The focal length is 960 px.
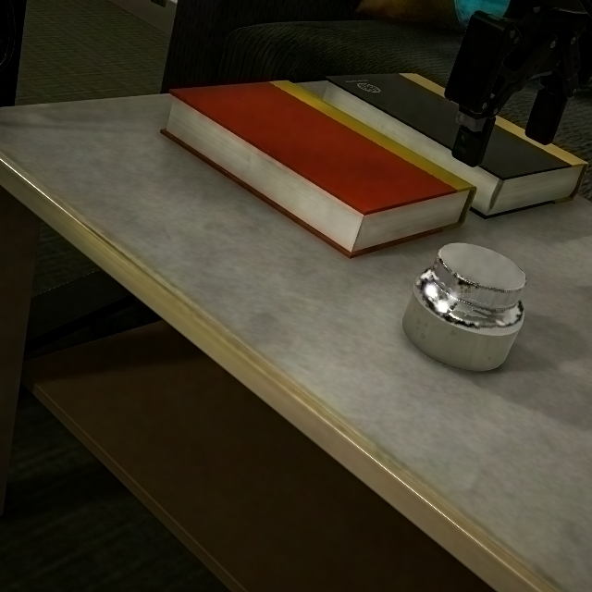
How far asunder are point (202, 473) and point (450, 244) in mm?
356

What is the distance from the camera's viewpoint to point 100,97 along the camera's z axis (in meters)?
2.15

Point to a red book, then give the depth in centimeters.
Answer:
(394, 203), 77.0 centimeters

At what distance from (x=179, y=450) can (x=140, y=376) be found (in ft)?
0.38

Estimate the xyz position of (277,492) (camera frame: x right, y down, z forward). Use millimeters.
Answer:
(-18, 183, 896)

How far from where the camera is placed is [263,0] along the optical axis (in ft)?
4.84

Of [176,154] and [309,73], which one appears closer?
[176,154]

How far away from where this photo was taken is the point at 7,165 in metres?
0.75

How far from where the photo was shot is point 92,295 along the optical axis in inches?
52.04

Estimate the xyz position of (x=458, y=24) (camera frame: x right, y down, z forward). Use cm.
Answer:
(26.6, -44.5, 157.6)

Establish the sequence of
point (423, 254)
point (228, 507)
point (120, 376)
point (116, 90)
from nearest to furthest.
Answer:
point (423, 254) → point (228, 507) → point (120, 376) → point (116, 90)

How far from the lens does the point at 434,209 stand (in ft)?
2.71

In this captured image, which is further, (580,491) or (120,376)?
(120,376)

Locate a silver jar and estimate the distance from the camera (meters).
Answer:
(450, 339), 0.646 meters

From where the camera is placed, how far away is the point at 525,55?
2.065 feet

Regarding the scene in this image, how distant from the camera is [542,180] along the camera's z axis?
0.94 metres

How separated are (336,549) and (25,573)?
1.116ft

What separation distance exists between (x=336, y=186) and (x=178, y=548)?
494 mm

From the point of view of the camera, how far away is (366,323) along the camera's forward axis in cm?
68.0
